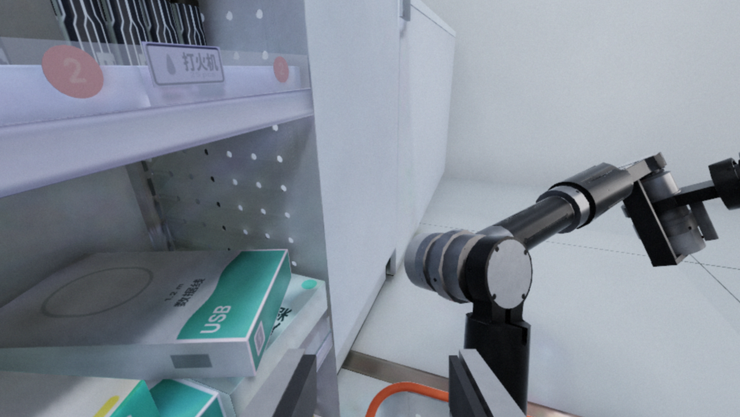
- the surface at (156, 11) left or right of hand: Left.
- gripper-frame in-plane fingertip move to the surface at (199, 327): Left 11.0 centimeters, down 3.5 centimeters.
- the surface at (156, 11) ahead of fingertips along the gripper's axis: 12.1 centimeters.
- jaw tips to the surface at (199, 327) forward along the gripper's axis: 11.4 centimeters.
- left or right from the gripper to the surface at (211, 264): Left.
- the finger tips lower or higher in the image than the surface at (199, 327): Lower.
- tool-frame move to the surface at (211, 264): Left 13.5 centimeters, down 1.1 centimeters, forward 17.4 centimeters.
